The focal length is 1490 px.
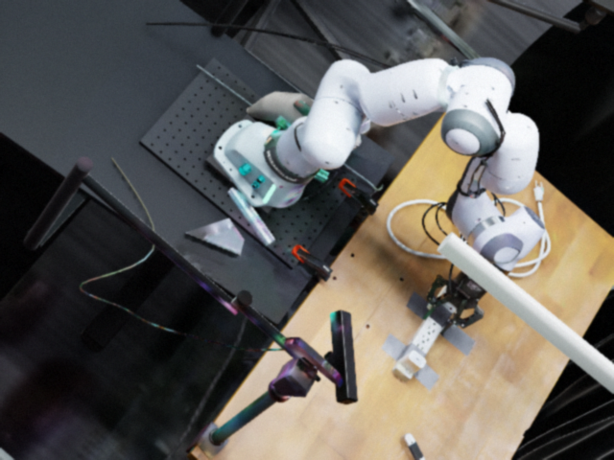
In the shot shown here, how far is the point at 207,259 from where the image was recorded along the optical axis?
3.279 meters

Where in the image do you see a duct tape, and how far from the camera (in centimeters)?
(395, 351), 339.1 centimeters

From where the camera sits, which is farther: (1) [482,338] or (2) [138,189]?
(1) [482,338]

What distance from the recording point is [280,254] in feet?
10.979

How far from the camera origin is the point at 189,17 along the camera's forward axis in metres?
3.505

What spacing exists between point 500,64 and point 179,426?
1484 mm

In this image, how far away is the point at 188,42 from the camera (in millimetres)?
3477

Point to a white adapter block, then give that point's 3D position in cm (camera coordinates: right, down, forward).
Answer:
[414,361], at (24.0, 29.3, 331.9)

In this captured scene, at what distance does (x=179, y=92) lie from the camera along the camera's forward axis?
3.415 metres

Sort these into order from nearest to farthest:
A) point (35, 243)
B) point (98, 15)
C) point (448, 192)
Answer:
point (35, 243) < point (98, 15) < point (448, 192)

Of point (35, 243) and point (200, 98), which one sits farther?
point (200, 98)

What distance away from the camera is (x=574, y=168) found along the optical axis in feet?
12.217

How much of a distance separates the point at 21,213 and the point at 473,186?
137.6cm

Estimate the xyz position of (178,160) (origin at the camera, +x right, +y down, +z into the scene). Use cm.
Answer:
(-28.6, -15.5, 333.1)

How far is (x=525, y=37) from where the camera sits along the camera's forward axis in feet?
16.276

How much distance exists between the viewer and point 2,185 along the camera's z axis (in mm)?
3983

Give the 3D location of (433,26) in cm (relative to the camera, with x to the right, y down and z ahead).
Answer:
(40.5, -65.5, 480.0)

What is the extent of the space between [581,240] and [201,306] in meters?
1.052

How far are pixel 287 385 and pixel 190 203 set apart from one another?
2.268ft
